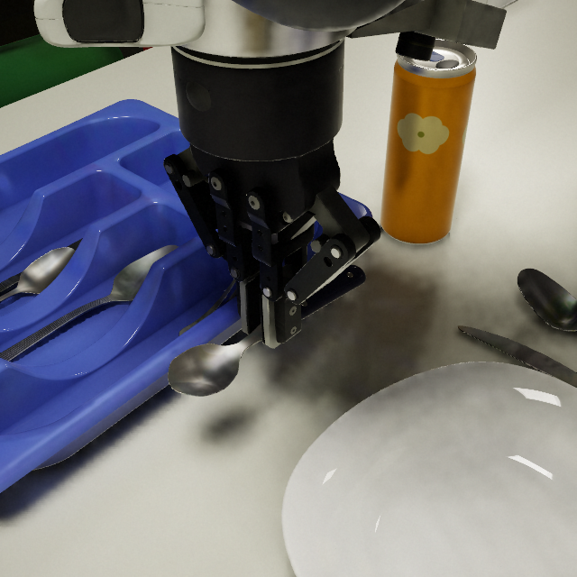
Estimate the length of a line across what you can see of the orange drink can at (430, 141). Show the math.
True span ≈ 5.7 cm
Edges: (387, 135), (464, 147)
Span in pixels = √((464 − 387)² + (147 − 135)²) = 78 px
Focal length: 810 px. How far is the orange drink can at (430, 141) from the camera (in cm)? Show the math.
Distance from the camera = focal length × true span / span in pixels = 810 × 5.7 / 78 = 59.2 cm
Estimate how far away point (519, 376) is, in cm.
47.3
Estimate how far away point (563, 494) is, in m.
0.45
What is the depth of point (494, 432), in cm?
46.9
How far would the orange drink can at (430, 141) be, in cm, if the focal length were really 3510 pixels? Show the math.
Distance from the camera = focal length × true span / span in pixels = 3510 × 5.7 / 78 = 256.5 cm
